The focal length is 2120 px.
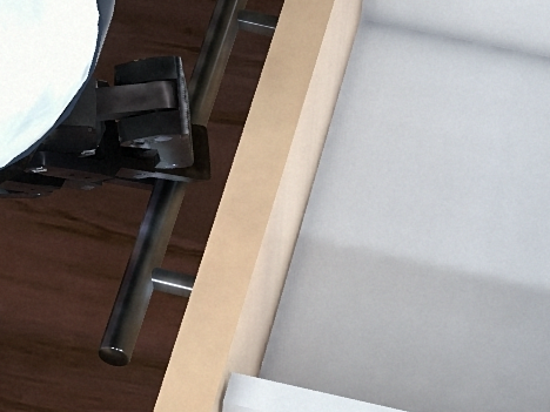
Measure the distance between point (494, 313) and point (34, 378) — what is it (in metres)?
0.87

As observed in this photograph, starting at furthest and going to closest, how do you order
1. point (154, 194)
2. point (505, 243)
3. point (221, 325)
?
point (505, 243), point (154, 194), point (221, 325)

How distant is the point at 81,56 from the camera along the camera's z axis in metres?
0.50

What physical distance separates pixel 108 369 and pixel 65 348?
0.130 ft

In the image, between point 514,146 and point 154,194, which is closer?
point 154,194

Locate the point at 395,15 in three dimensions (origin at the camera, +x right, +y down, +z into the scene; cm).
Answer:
(5.1, -8.0, 89.7)

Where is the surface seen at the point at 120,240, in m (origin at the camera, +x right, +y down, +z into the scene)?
(-0.126, 0.028, 1.722)

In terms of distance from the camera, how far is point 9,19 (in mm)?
472

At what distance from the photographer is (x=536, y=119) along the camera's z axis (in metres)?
0.88

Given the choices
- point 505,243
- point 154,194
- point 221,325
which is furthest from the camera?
point 505,243

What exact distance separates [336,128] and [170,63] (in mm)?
183

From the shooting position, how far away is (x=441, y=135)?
2.846 feet

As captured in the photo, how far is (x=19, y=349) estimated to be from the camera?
1656 mm

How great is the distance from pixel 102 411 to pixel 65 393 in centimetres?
3.3

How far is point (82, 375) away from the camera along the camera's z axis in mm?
1645

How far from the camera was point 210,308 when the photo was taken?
703 mm

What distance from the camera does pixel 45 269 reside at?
170.2 centimetres

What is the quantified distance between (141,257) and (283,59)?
0.09 metres

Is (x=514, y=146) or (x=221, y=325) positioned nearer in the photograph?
(x=221, y=325)

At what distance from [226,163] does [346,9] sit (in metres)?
0.94

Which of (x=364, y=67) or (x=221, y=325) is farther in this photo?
(x=364, y=67)

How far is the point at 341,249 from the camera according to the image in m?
0.83

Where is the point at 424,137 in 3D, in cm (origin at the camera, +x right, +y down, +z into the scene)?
(6.1, -2.8, 86.6)
